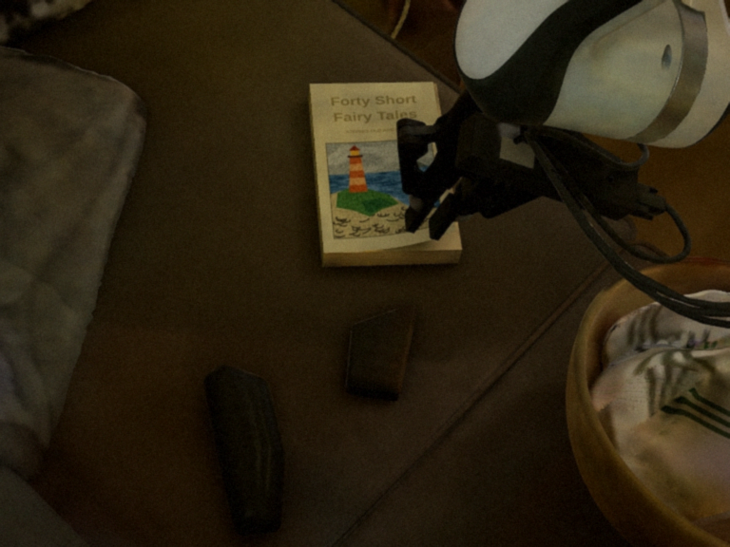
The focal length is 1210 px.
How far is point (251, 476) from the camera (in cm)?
94.4
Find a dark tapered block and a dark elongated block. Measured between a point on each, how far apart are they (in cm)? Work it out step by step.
Dark tapered block: at (368, 375), depth ~ 103.2 cm
Dark elongated block: at (239, 396), depth ~ 97.8 cm
Gap across the image ~ 10.5 cm
Depth gap = 103.2 - 97.8 = 5.4 cm
Distance = sqrt(gap across the image**2 + depth gap**2) = sqrt(10.5**2 + 5.4**2) = 11.8 cm
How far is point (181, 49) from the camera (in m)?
1.226
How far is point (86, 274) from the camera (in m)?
1.059
